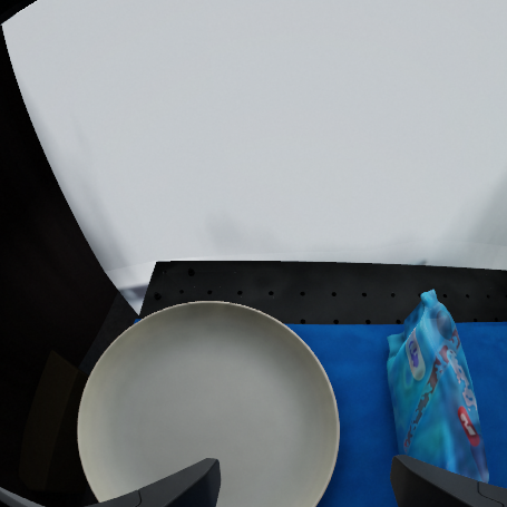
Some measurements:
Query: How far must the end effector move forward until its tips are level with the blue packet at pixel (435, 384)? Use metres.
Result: 0.075
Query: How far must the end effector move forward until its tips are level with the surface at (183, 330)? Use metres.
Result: 0.159
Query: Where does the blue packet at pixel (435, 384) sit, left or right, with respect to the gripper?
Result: right
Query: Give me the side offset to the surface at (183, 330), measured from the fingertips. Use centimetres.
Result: left: 9.9
